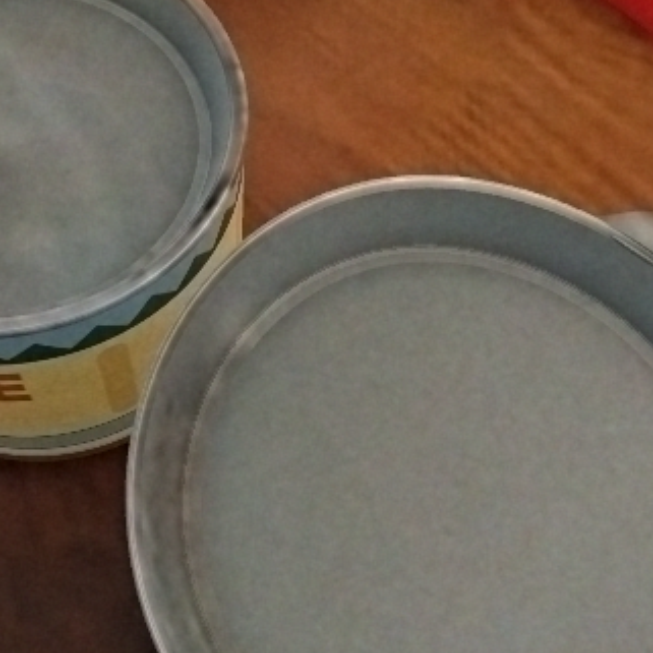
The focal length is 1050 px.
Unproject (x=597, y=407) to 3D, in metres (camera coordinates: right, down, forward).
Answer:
(0.028, 0.008, 0.107)

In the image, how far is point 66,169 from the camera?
0.145 meters

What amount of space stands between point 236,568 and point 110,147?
0.072 meters

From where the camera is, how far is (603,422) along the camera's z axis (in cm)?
10.7

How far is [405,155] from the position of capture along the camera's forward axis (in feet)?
0.677

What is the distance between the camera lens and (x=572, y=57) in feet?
0.721

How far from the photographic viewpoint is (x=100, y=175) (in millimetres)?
145

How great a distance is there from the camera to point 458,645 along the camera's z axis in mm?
96

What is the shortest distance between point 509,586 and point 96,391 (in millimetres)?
75

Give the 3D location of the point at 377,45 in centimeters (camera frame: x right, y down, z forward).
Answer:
(1.1, -5.9, 21.7)

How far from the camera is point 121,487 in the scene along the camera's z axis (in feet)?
0.576

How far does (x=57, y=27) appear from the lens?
15.4 centimetres

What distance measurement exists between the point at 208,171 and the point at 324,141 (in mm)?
64

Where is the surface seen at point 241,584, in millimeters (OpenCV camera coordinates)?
(-8, 23, 96)

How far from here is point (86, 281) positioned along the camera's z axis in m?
0.138
